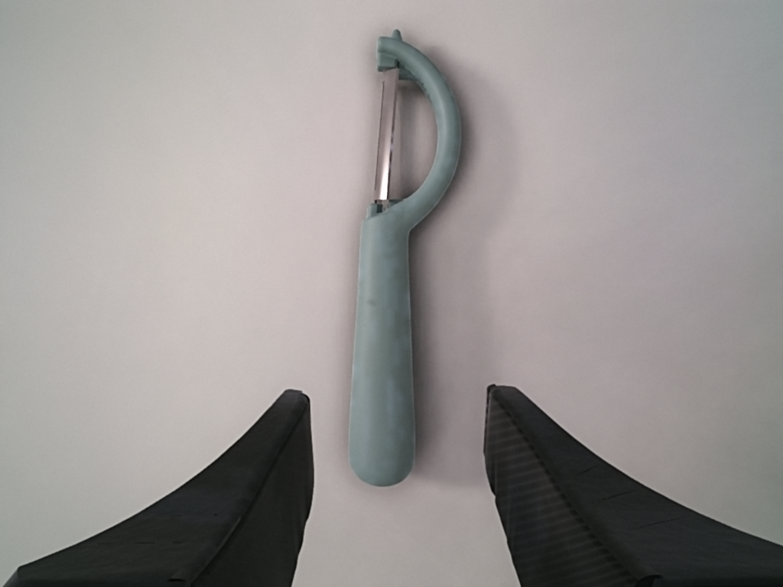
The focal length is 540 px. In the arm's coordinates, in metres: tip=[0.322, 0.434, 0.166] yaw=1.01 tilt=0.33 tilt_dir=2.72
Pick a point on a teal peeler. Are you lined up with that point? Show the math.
Teal peeler: pixel (385, 231)
Where the gripper would land: (405, 376)
Gap right in the picture ≈ -0.007 m
Gap up in the picture ≈ 0.051 m
Picture right, in the arm's axes = (cos(yaw), sin(yaw)) = (cos(1.01), sin(1.01)) = (0.532, 0.847)
Picture up, in the arm's axes = (-sin(yaw), cos(yaw)) = (-0.847, 0.532)
Move = gap right * picture right + gap up * picture up = -0.007 * (0.532, 0.847) + 0.051 * (-0.847, 0.532) = (-0.047, 0.021) m
Goal = tip + move = (0.322, 0.434) + (-0.047, 0.021) = (0.275, 0.455) m
Distance to move = sqrt((-0.047)^2 + 0.021^2) = 0.051 m
Lined up (within 0.02 m)? 0.051 >= 0.02, so no
